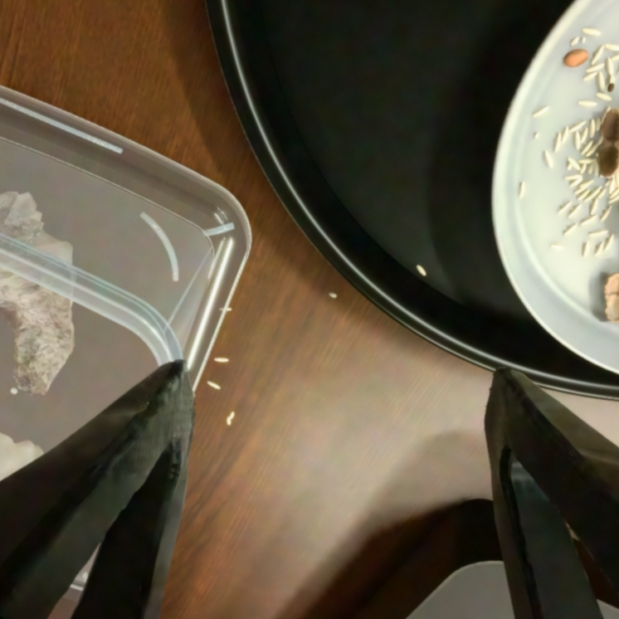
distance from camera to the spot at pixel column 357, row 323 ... 27 cm
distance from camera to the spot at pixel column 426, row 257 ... 24 cm
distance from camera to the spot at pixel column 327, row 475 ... 32 cm
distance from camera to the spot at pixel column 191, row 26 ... 21 cm
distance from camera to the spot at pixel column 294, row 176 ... 21 cm
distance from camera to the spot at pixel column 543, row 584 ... 8 cm
